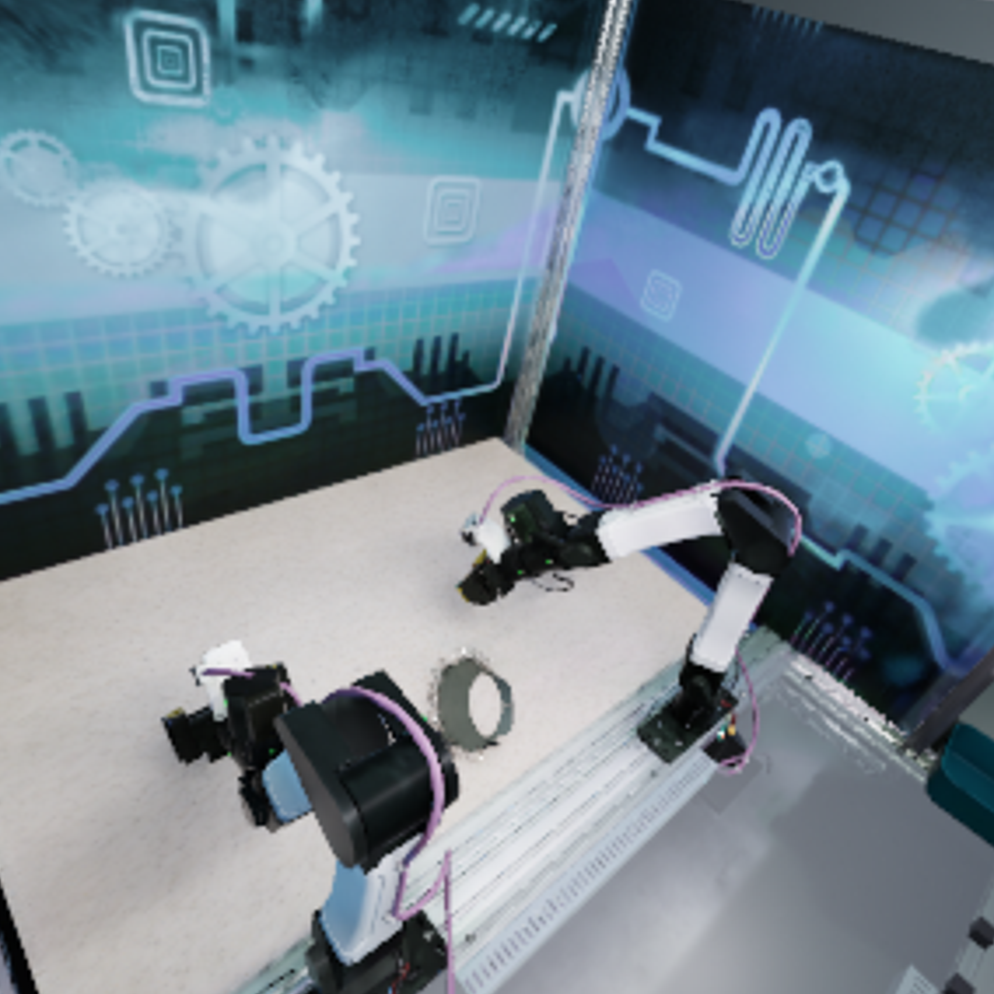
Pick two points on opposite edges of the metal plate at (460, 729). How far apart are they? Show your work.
Physical size ≈ 16.3 cm
Edges: (441, 660), (497, 745)
Size in the image = √((497 − 441)² + (745 − 660)²) = 102 px
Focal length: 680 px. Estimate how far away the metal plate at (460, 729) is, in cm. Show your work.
Distance = focal length × physical size / size in the image = 680 × 16.3 / 102 = 108.7 cm
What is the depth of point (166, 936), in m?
0.723
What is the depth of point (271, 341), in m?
1.110
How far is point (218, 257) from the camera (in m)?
0.978
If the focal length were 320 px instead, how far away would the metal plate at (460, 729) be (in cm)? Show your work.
Distance = focal length × physical size / size in the image = 320 × 16.3 / 102 = 51.1 cm
